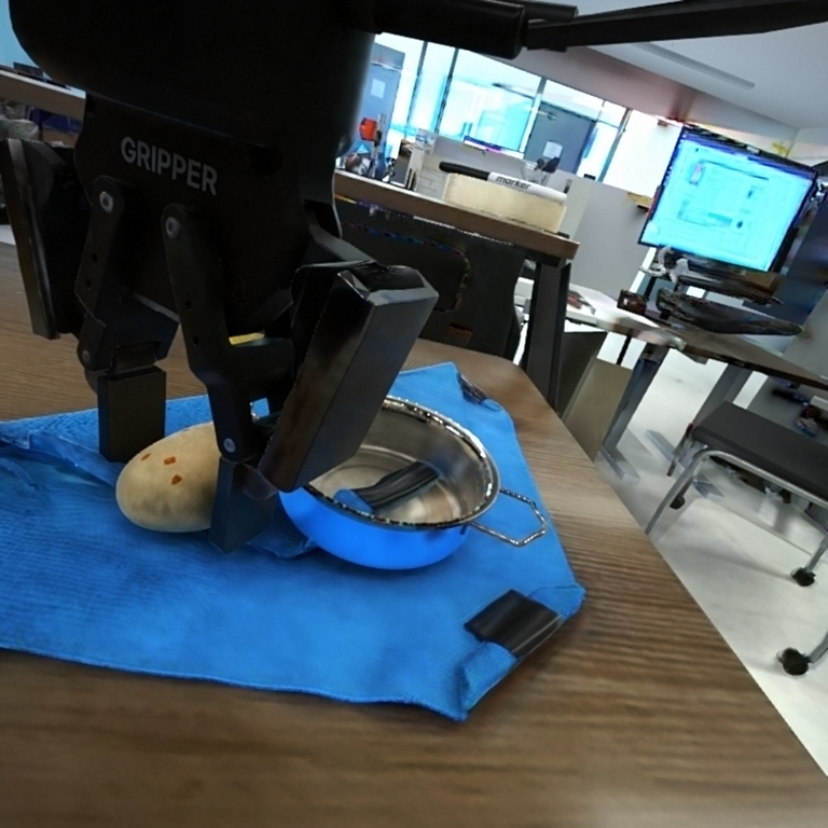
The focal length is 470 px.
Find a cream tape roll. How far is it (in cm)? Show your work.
Location: (510, 199)
Edges: (445, 184), (561, 219)
Size in the image = √((561 - 445)² + (219 - 184)²) = 121 px
Physical size ≈ 11.0 cm
Depth = focal length · physical size / size in the image = 470 · 11.0 / 121 = 42.7 cm
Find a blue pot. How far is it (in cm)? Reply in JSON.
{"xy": [421, 428], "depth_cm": 24.6}
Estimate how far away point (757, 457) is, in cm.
121.3
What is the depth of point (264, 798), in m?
0.12
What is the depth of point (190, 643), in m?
0.14
